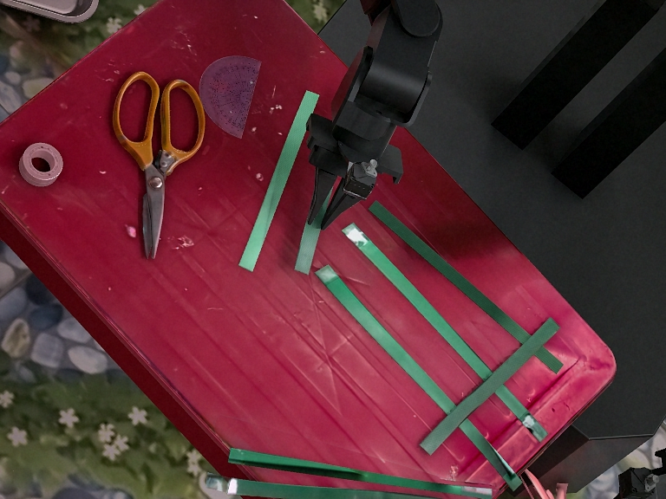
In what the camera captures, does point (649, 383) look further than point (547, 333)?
Yes

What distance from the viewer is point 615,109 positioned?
3.04 meters

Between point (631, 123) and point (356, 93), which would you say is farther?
point (631, 123)

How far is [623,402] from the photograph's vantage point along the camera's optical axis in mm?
3093

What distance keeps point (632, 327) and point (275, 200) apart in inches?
23.38

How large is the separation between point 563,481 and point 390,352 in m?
0.56

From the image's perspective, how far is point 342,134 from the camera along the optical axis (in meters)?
2.66

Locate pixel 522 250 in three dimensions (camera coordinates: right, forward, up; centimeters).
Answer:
(22.5, 312.8, -0.2)

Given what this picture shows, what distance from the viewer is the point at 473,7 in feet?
10.66

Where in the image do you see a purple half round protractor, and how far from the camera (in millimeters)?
(228,88), 2779 millimeters

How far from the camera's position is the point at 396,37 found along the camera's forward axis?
2.63m

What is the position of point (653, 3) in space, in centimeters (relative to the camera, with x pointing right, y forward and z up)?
(35.1, 288.8, 27.0)

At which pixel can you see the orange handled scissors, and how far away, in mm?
[153,181], 2690 mm

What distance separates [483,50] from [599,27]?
293 millimetres

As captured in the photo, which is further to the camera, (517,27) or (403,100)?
(517,27)

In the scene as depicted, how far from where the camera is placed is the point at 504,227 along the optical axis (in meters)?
3.13

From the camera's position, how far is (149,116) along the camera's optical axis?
2.72 m

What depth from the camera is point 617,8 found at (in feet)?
9.58

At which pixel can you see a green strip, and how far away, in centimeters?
(500, 379), 275.3 centimeters

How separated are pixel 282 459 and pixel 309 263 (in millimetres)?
212
